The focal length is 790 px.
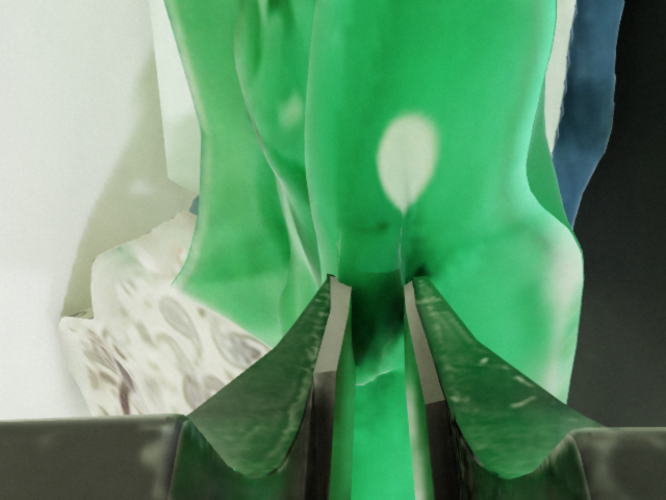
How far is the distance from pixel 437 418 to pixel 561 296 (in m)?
0.100

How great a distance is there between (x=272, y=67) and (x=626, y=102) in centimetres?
17.3

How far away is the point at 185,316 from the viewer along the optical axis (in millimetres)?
365

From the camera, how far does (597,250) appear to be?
0.357m

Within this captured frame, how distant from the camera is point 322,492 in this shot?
3.40 inches

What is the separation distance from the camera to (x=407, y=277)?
0.156 meters

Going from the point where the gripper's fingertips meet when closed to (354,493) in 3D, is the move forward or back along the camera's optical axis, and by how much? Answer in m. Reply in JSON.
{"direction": "forward", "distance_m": 0.030}

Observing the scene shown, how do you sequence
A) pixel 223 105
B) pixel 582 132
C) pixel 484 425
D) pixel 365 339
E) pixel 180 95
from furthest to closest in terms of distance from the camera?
pixel 180 95 > pixel 582 132 > pixel 223 105 > pixel 365 339 > pixel 484 425

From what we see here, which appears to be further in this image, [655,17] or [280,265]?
[655,17]

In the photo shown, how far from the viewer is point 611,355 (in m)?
0.372

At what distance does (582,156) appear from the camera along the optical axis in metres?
0.303

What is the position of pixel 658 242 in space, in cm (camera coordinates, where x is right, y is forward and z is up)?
(13.9, 33.6, 0.3)

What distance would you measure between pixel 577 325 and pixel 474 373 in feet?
0.336

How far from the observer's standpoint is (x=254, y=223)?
0.908 ft

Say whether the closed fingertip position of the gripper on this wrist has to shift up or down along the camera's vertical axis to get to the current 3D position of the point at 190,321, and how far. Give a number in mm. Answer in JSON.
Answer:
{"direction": "down", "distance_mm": 28}

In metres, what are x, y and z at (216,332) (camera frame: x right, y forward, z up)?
(-0.052, 0.357, -0.037)

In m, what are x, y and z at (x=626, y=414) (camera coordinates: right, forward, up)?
(0.141, 0.377, -0.079)

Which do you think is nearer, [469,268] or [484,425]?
[484,425]

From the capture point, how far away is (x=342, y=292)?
132 millimetres

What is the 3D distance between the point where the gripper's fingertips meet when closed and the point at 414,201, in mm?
16

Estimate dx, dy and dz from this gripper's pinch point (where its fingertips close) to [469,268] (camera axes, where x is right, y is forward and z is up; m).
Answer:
(0.020, 0.016, 0.000)

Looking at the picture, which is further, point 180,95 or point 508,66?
point 180,95

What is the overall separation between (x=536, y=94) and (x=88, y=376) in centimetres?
36.3

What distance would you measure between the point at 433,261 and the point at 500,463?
0.092 meters

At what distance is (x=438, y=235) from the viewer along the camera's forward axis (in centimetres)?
15.0

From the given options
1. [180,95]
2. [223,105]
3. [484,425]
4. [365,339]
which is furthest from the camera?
[180,95]
